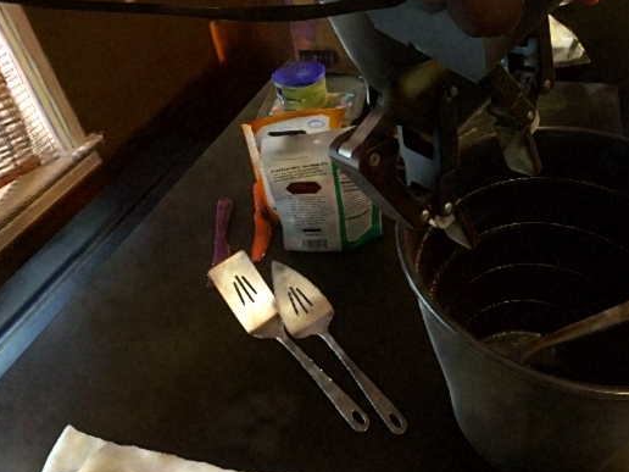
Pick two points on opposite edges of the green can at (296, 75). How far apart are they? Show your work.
True span ≈ 9.3 cm
Edges: (271, 75), (325, 75)
Span in the image = 325 − 271 = 54 px
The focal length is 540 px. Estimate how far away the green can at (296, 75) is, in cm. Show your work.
Depth = focal length × true span / span in the image = 540 × 9.3 / 54 = 93.0 cm
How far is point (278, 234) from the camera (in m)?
0.801
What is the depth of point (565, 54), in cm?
114.3
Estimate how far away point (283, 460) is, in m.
0.551
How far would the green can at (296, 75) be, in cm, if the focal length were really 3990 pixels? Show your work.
Depth = focal length × true span / span in the image = 3990 × 9.3 / 54 = 687.2 cm
